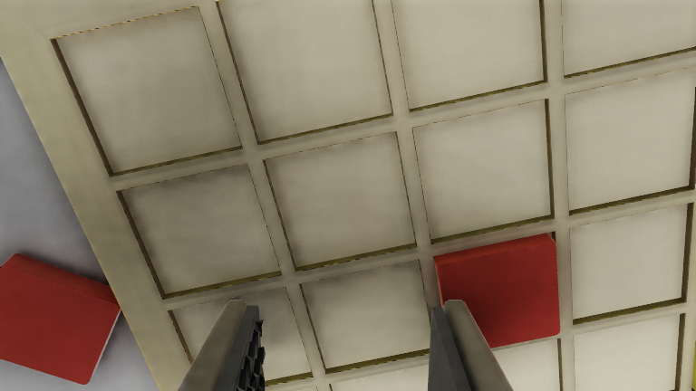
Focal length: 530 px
From the camera, how far is the red tile @ column 515, row 275?
Answer:
4.5 in
Depth-wise, point column 572, row 10 or point column 98, row 318: which comes first?
Answer:
Point column 572, row 10
Find the depth of point column 162, row 86.
Answer:
3.9 in
